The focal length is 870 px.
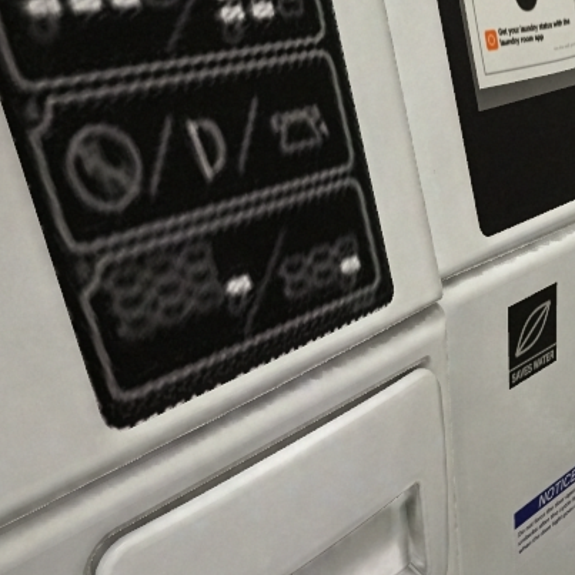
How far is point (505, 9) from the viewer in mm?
339

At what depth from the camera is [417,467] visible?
0.951 feet

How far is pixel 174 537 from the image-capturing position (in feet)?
0.72

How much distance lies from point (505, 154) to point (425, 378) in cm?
10.3

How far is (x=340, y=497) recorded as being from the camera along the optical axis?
0.856ft

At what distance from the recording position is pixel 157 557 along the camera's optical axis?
0.712ft

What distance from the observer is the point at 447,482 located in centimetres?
30.8

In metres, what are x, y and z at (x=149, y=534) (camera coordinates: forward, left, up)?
(0.215, 0.035, -0.062)

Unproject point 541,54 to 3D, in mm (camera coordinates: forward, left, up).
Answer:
(354, -101, 91)

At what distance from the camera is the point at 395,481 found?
0.923 ft

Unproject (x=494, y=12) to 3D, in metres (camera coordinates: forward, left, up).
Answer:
(0.335, -0.077, 0.102)

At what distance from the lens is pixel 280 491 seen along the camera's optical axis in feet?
0.80

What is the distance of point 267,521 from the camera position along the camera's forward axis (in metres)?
0.24
